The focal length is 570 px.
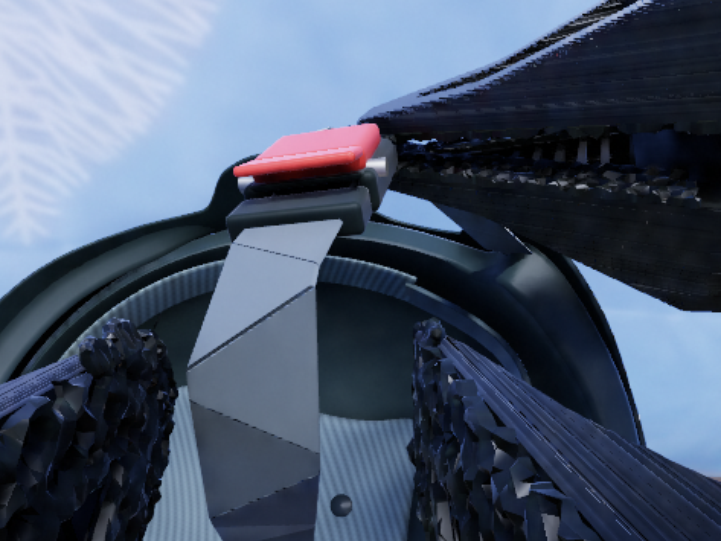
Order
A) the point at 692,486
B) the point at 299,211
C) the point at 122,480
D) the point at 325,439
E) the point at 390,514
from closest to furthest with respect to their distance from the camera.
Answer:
the point at 692,486, the point at 122,480, the point at 299,211, the point at 390,514, the point at 325,439

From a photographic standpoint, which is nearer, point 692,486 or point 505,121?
point 692,486

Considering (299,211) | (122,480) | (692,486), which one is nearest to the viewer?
(692,486)

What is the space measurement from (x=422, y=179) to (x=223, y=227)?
0.165 meters

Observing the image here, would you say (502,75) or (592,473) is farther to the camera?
(502,75)

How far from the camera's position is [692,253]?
0.095 metres

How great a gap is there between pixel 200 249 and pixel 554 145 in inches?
6.64

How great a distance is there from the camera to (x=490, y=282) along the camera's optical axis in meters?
0.209

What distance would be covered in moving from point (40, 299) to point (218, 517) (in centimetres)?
19.4

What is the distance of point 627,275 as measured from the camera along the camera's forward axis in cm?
10.4

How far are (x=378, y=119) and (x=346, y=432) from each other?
0.196m

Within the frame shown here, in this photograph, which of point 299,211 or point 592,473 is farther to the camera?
point 299,211

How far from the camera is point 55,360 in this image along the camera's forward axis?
24.5 centimetres

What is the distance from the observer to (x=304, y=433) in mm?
84

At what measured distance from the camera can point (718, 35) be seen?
81mm

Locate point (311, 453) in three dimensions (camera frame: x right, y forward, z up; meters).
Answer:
(-0.007, 0.085, -0.028)

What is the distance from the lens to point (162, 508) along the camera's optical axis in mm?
263

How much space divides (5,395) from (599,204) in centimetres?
9.2

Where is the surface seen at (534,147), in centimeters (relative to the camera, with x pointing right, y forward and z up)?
(4.1, 13.9, 2.9)

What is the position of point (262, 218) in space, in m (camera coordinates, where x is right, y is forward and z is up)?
(-0.017, 0.100, 0.009)

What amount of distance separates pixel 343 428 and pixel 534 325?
0.126 metres

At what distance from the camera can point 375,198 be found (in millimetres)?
105

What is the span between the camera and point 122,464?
0.215 feet
